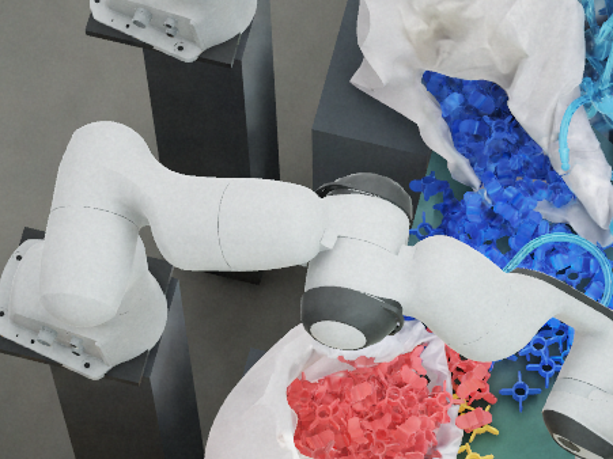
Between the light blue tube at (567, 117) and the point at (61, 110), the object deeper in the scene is the point at (61, 110).
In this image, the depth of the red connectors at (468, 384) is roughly 445 centimeters.
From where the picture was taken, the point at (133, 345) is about 429 centimeters away.
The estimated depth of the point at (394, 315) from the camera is 390 centimeters.
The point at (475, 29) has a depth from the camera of 442 centimeters.
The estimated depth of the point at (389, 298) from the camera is 390 centimeters.
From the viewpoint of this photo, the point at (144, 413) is 448 centimeters away.
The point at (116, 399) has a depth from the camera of 445 centimeters.
